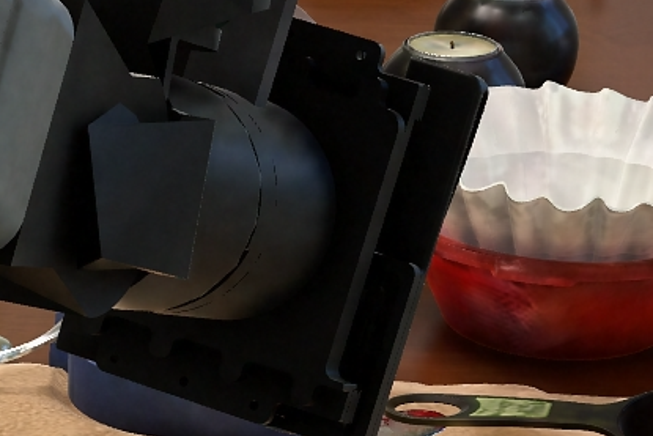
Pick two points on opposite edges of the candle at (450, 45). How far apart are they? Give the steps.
Real size: about 4.2 cm
Edges: (407, 45), (498, 45)
Size in the image = 498 - 407 = 91 px
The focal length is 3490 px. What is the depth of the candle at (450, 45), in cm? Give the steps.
Distance = focal length * real size / size in the image = 3490 * 4.2 / 91 = 161.1 cm
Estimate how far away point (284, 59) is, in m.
0.883
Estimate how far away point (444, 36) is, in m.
1.562
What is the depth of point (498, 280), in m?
1.332
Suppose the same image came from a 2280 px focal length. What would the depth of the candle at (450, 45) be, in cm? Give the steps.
Distance = focal length * real size / size in the image = 2280 * 4.2 / 91 = 105.2 cm
